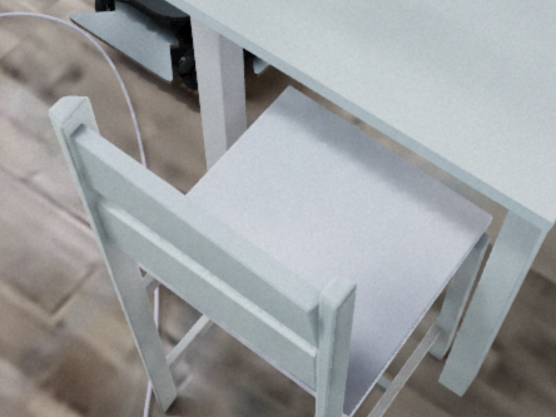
Q: Who's closer to the camera, the white chair at pixel (253, 256) or the point at (297, 109)?
A: the white chair at pixel (253, 256)
Q: Is the point at (192, 334) less than 0.66 m away from where the picture was taken? (Y/N)
A: N
Q: Find the depth of the point at (494, 190). Round it.
A: 1.0 m
